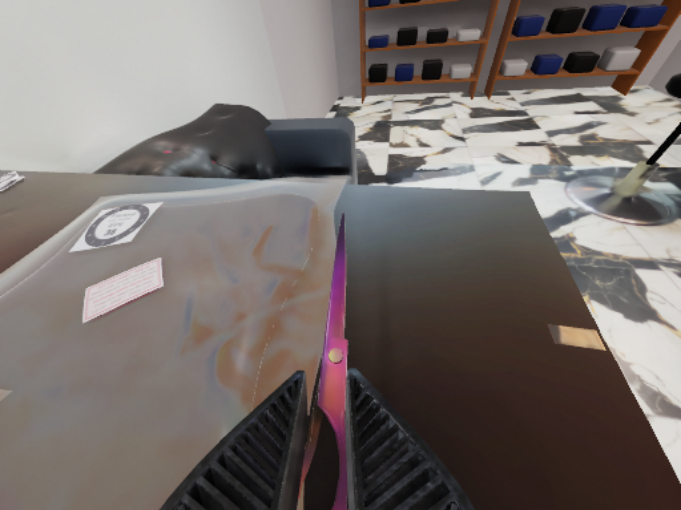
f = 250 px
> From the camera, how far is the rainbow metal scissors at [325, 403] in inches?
3.7
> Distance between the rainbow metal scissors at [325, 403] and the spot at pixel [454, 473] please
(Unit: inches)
2.8
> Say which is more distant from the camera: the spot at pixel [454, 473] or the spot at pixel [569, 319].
spot at pixel [569, 319]
